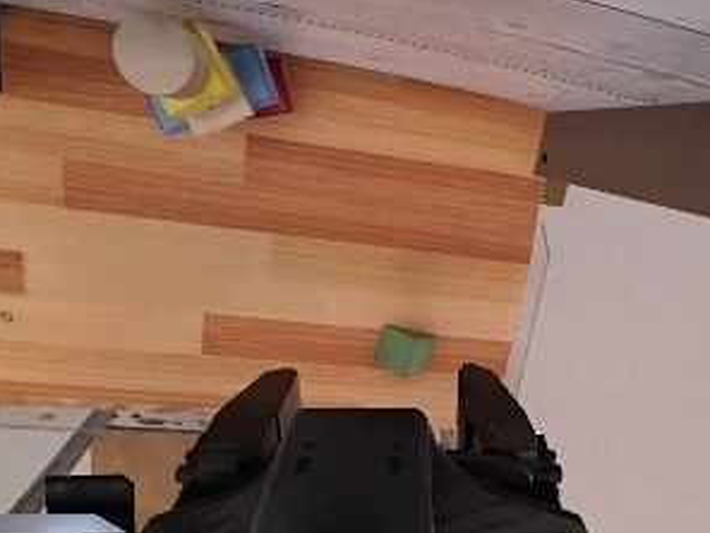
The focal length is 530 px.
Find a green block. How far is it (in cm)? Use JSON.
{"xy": [396, 354], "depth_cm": 37.4}
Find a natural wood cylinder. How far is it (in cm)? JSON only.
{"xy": [181, 66], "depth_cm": 19.6}
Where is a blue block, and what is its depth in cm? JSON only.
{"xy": [255, 75], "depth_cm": 26.7}
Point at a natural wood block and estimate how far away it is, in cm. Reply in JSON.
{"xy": [219, 114], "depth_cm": 25.7}
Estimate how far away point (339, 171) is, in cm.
34.3
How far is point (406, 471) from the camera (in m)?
0.09
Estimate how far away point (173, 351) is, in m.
0.36
